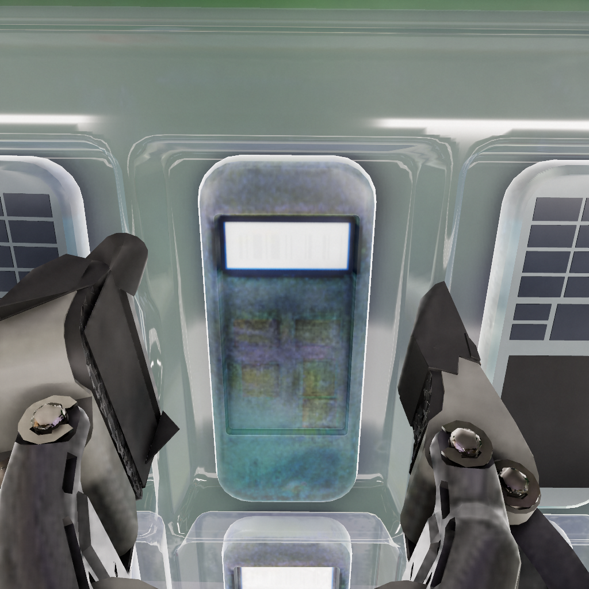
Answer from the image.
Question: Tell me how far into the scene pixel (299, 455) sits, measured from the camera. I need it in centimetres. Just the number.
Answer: 17.6

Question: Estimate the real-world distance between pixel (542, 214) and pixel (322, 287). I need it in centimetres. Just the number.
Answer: 6.8

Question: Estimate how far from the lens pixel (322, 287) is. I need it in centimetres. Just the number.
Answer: 15.6

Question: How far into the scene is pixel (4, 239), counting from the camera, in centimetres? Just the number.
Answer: 14.6

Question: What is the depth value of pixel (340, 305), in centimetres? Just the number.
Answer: 15.8

